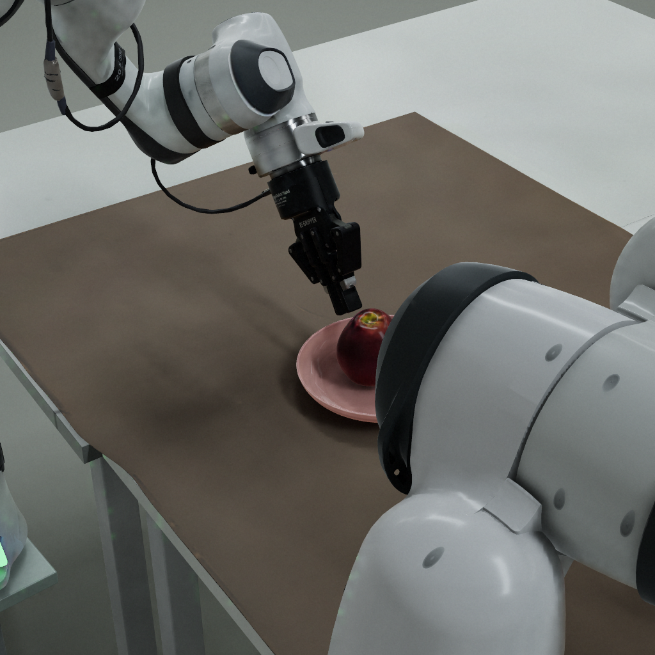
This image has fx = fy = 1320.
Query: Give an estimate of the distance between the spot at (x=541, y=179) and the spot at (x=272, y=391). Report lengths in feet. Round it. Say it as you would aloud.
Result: Two feet
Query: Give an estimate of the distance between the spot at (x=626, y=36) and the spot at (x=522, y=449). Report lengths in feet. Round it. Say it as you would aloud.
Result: Six feet
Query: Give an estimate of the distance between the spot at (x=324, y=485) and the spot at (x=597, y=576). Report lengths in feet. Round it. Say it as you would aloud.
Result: One foot
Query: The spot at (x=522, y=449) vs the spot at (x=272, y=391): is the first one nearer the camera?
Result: Yep
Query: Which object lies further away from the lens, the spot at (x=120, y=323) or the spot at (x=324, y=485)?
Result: The spot at (x=120, y=323)
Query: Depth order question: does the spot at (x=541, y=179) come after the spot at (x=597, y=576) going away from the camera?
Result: Yep
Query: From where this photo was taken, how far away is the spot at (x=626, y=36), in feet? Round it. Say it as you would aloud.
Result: Eight feet
